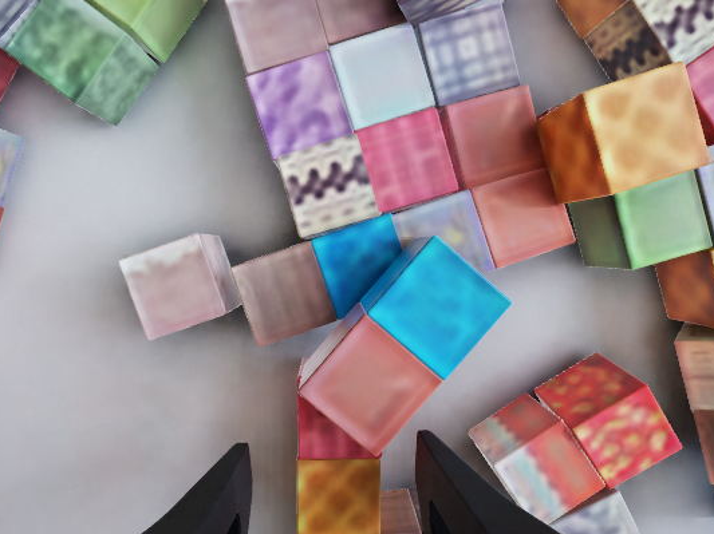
1. Identify whether the point at (423,225) is left or right of the gripper in the image.
Right
2. For alignment with the pale pink block at (168,273), how should the TCP move sideways and vertically in the tool frame? (Unit: cm)
Left: 3.8 cm, up: 4.2 cm
3. How much do I need to move up or down, in my own frame, to center the gripper on the point at (423,225)? (Unit: cm)
Up: 5.3 cm
4. How much should the end effector move right or left, up or down, and forward or back to get to the point at (466,225)? (Unit: cm)
Right: 3.2 cm, up: 5.3 cm, forward: 1.7 cm
5. For the TCP to reach the point at (682,197), what translation is needed in the TCP frame? (Unit: cm)
Right: 8.2 cm, up: 5.9 cm, forward: 1.8 cm
